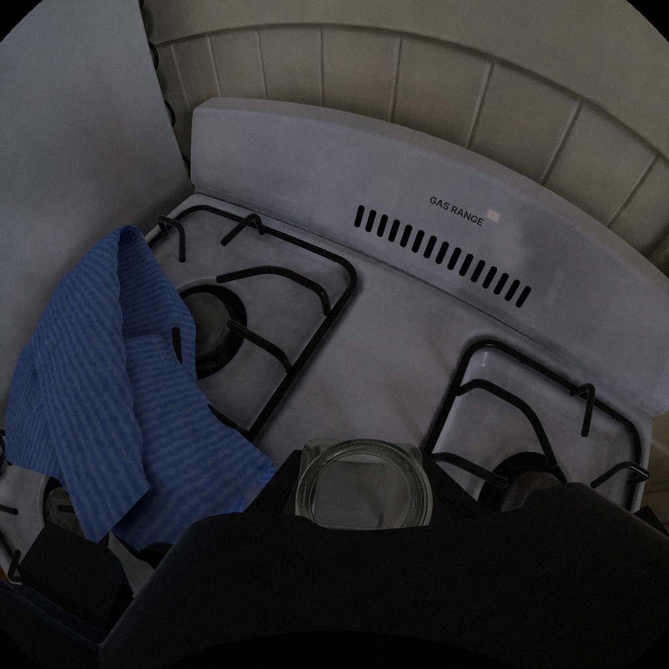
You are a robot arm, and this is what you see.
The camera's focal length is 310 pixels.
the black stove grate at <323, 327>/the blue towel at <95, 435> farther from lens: black stove grate
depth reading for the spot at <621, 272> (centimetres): 15.9
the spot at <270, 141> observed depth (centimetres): 24.3
